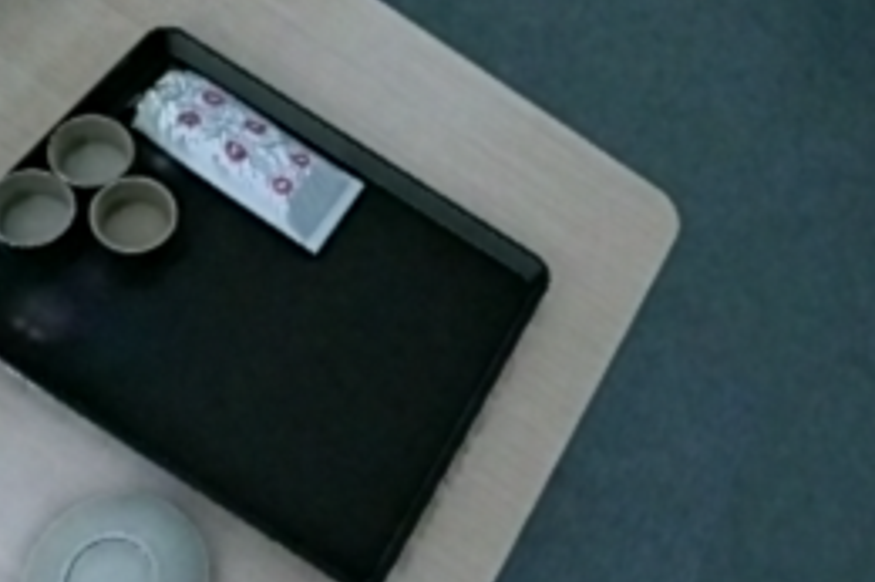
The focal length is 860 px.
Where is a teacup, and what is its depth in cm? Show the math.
Pixel: (143, 227)
Edge pixels: (134, 179), (134, 268)
Size in the image = 268 - 179 = 89 px
Real size ≈ 6.4 cm
Depth = focal length × real size / size in the image = 860 × 6.4 / 89 = 61.8 cm
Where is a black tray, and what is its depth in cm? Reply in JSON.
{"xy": [247, 317], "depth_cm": 61.8}
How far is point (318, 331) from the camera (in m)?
0.626
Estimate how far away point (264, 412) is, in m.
0.595
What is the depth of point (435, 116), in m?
0.727
